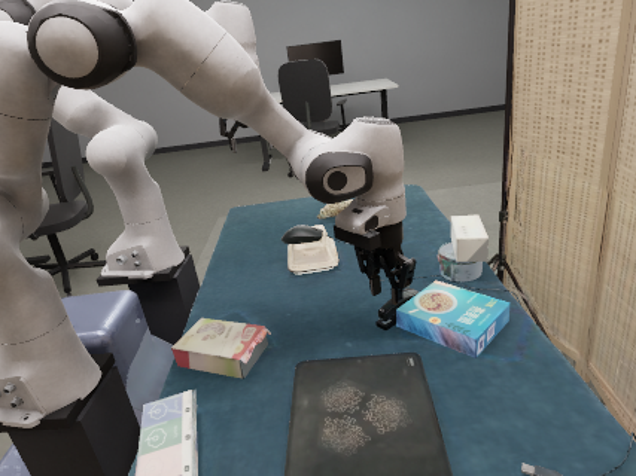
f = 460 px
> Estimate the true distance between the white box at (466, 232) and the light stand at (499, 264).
981 millimetres
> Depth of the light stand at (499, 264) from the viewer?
1883 millimetres
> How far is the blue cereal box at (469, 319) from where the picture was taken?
836 millimetres
